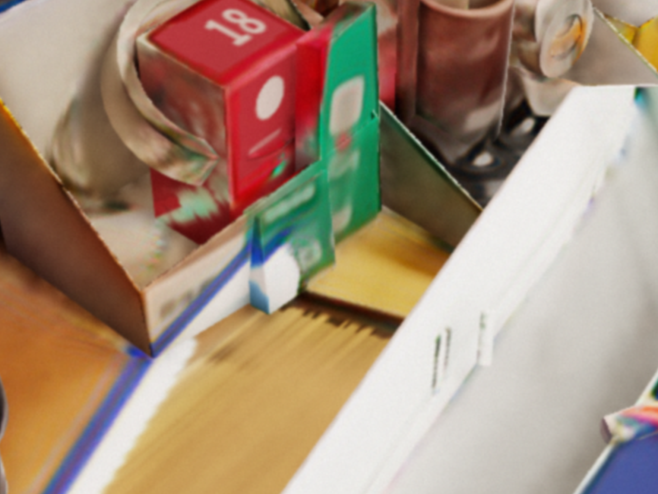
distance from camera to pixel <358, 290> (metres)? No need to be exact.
roughly 0.52 metres
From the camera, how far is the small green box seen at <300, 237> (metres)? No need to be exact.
roughly 0.51 metres
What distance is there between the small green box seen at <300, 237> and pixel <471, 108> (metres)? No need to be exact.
roughly 0.09 metres
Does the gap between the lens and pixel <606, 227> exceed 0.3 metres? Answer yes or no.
yes
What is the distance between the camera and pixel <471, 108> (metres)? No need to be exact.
roughly 0.55 metres
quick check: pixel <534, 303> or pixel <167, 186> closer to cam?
pixel <534, 303>
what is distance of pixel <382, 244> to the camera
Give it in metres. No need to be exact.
roughly 0.54 metres
